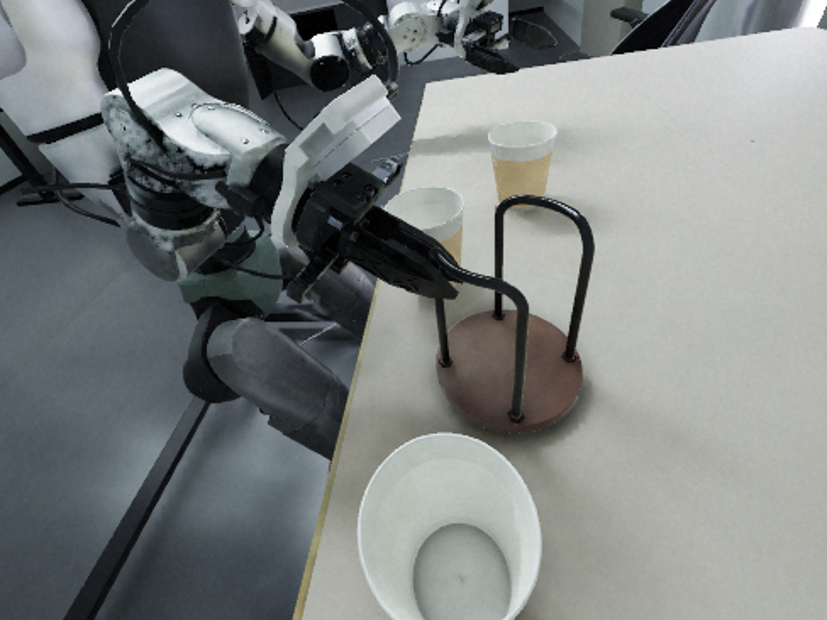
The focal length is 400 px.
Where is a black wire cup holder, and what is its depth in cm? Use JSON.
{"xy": [492, 348], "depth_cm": 30.7}
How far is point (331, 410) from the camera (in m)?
0.547
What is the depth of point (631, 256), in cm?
37.8
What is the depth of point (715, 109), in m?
0.587
